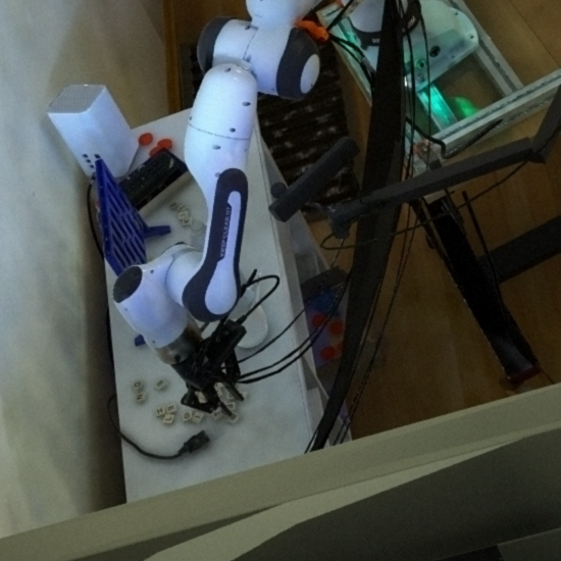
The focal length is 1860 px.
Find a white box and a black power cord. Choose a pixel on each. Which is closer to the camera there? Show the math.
White box: pixel (71, 114), depth: about 373.8 cm
Black power cord: pixel (189, 446), depth: about 336.0 cm
Depths: 336.0 < 373.8
Answer: black power cord
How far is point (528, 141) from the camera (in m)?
2.95
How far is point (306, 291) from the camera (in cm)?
407.2
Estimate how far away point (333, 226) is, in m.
3.02
